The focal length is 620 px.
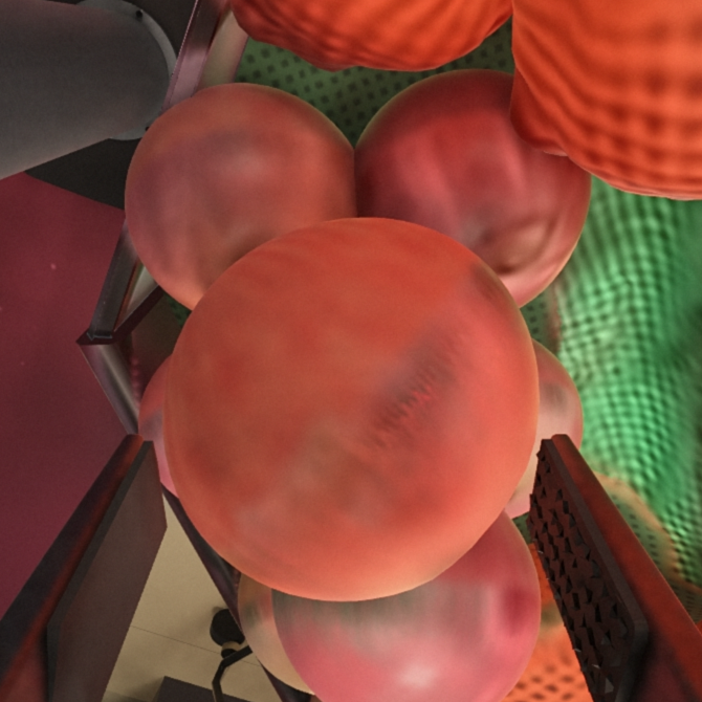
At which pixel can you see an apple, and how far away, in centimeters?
[314,429], 10.1 centimeters

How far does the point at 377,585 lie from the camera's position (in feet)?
0.375

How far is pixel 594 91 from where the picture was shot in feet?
0.440

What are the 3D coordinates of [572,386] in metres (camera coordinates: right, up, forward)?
(0.083, -0.013, 0.235)

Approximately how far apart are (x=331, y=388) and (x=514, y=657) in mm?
114

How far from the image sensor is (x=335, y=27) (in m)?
0.163

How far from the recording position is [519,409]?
11.5 cm

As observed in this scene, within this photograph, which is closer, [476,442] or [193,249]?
[476,442]

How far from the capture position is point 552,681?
254 millimetres

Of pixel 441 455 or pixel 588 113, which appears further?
pixel 588 113

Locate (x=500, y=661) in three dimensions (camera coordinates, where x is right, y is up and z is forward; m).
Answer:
(0.040, -0.083, 0.165)

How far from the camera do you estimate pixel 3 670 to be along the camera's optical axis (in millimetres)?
83

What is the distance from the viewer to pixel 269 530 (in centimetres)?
10.8

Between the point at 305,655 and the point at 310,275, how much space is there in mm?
114

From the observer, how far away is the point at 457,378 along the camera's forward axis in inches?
4.15

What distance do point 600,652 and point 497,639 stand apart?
6.6cm

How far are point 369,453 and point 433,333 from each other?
0.076 ft

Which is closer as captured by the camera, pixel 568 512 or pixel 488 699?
pixel 568 512
